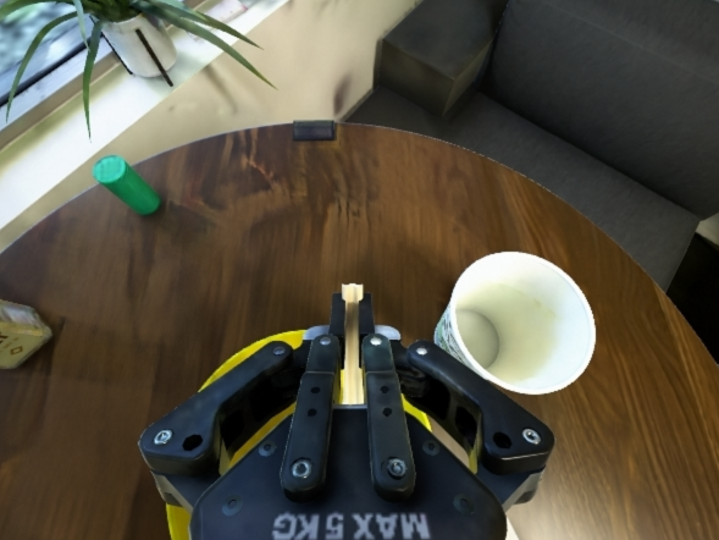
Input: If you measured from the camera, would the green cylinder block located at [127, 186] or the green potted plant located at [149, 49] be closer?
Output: green cylinder block
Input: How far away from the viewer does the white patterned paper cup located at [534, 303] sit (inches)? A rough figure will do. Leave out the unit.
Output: 10
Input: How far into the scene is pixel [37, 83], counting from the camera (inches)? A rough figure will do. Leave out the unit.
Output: 25
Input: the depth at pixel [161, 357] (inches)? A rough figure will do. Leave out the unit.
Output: 12
